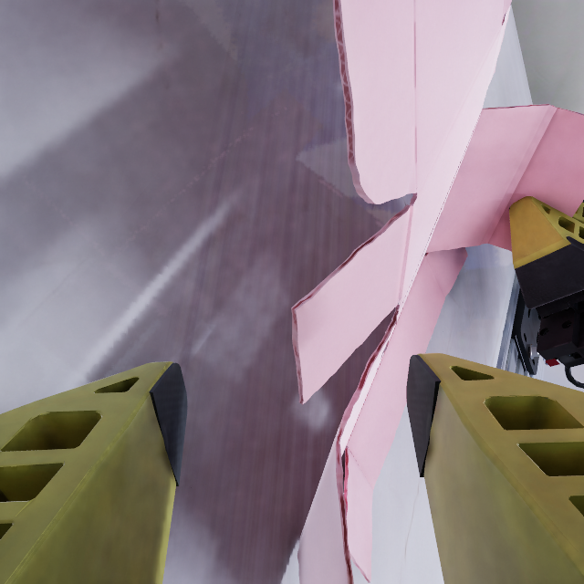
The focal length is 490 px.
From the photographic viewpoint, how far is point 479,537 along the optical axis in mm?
66

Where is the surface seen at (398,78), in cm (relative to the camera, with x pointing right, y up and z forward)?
(2.1, 4.2, 9.7)

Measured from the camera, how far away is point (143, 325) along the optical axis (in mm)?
147

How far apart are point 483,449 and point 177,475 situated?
0.059m

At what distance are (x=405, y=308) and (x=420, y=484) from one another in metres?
0.107

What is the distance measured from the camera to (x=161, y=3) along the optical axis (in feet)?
0.528

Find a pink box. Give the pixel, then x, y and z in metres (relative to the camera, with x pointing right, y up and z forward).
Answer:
(428, 104), at (0.034, 0.046, 0.121)

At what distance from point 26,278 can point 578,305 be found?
0.313 m

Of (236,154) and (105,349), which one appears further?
(236,154)

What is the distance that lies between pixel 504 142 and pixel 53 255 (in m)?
0.237

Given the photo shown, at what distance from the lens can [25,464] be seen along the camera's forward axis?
0.064 meters

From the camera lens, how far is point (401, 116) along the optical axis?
0.103 metres

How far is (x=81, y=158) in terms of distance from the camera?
13.5cm

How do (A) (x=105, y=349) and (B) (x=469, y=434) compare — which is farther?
(A) (x=105, y=349)

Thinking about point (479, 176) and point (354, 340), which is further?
point (479, 176)

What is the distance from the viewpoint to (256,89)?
19.7 centimetres

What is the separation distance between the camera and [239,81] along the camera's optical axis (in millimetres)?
189

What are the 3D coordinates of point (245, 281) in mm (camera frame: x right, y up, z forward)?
(-17, 4, 184)
